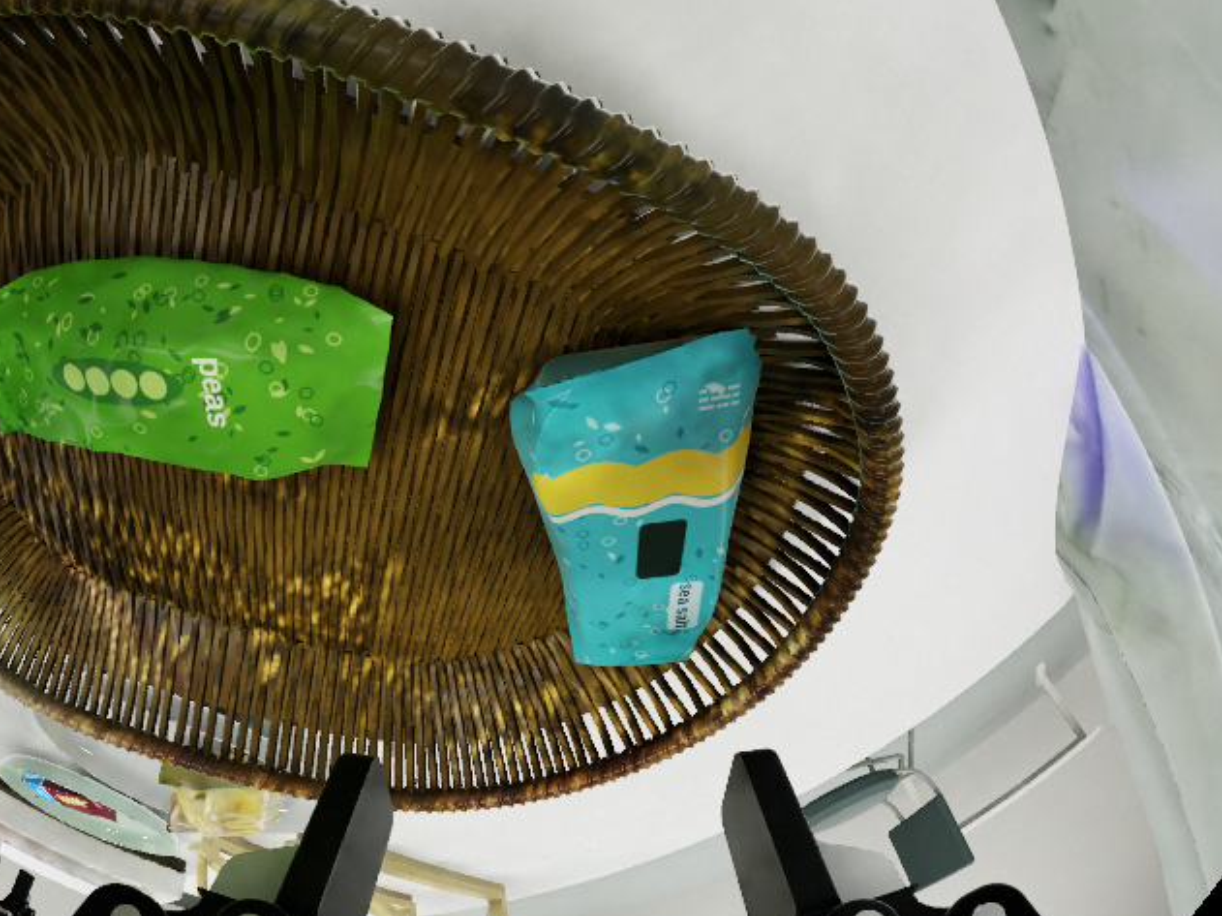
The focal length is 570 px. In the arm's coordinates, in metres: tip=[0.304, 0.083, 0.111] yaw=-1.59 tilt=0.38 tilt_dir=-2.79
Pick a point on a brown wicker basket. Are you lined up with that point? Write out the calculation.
Brown wicker basket: at (306, 190)
Spot straight below the gripper: (518, 513)
Offset right in the image: about -0.043 m
Offset up in the image: about 0.096 m
Image right, in the arm's axes = (cos(yaw), sin(yaw)) = (cos(-1.59), sin(-1.59)) = (-0.019, -1.000)
Image up, in the arm's axes = (-sin(yaw), cos(yaw)) = (1.000, -0.019)
Move = offset right * image right + offset up * image up = -0.043 * (-0.019, -1.000) + 0.096 * (1.000, -0.019) = (0.097, 0.041) m
Goal = tip + move = (0.304, 0.083) + (0.097, 0.041) = (0.401, 0.124) m
Distance to move = sqrt(0.097^2 + 0.041^2) = 0.105 m
Lined up (within 0.02 m)? 0.105 >= 0.02, so no
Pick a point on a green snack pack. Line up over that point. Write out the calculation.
Green snack pack: at (159, 326)
Spot straight below the gripper: (518, 513)
Offset right in the image: about -0.078 m
Offset up in the image: about 0.075 m
Image right, in the arm's axes = (cos(yaw), sin(yaw)) = (cos(-1.59), sin(-1.59)) = (-0.019, -1.000)
Image up, in the arm's axes = (-sin(yaw), cos(yaw)) = (1.000, -0.019)
Move = offset right * image right + offset up * image up = -0.078 * (-0.019, -1.000) + 0.075 * (1.000, -0.019) = (0.076, 0.077) m
Goal = tip + move = (0.304, 0.083) + (0.076, 0.077) = (0.380, 0.160) m
Distance to move = sqrt(0.076^2 + 0.077^2) = 0.108 m
Lined up before the move (within 0.02 m)? 0.108 >= 0.02, so no
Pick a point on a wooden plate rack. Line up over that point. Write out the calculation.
Wooden plate rack: at (430, 872)
Spot straight below the gripper: (518, 513)
Offset right in the image: about -0.101 m
Offset up in the image: about -0.426 m
Image right, in the arm's axes = (cos(yaw), sin(yaw)) = (cos(-1.59), sin(-1.59)) = (-0.019, -1.000)
Image up, in the arm's axes = (-sin(yaw), cos(yaw)) = (1.000, -0.019)
Move = offset right * image right + offset up * image up = -0.101 * (-0.019, -1.000) + (-0.426) * (1.000, -0.019) = (-0.424, 0.109) m
Goal = tip + move = (0.304, 0.083) + (-0.424, 0.109) = (-0.120, 0.192) m
Distance to move = sqrt((-0.424)^2 + 0.109^2) = 0.438 m
Lined up before the move (within 0.02 m)? 0.438 >= 0.02, so no
